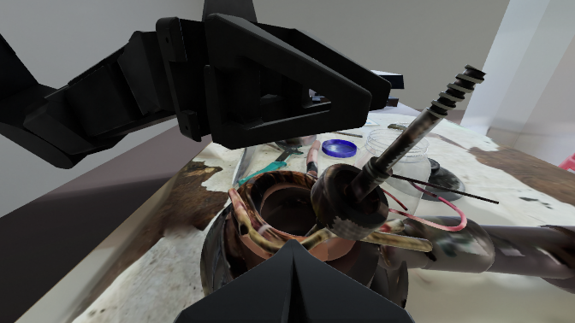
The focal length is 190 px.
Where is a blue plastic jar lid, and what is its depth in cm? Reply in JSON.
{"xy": [334, 146], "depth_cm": 43.9}
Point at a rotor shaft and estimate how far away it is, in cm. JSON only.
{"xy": [337, 208], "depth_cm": 10.7}
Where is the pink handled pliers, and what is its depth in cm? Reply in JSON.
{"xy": [314, 149], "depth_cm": 38.7}
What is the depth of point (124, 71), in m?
0.194
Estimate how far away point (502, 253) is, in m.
0.139
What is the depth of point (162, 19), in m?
0.093
